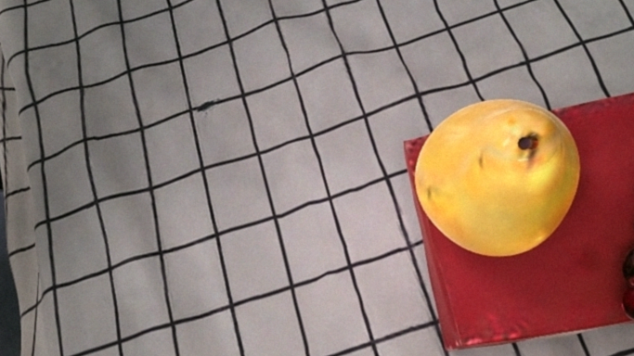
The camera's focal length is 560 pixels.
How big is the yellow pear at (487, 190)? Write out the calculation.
True span ~ 7.2 cm
Endpoints: (456, 243), (539, 105)
Apparent span = sqrt((539 - 456)**2 + (243 - 105)**2) = 161 px
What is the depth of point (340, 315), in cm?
33.4
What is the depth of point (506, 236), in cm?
24.0
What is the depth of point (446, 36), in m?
0.39
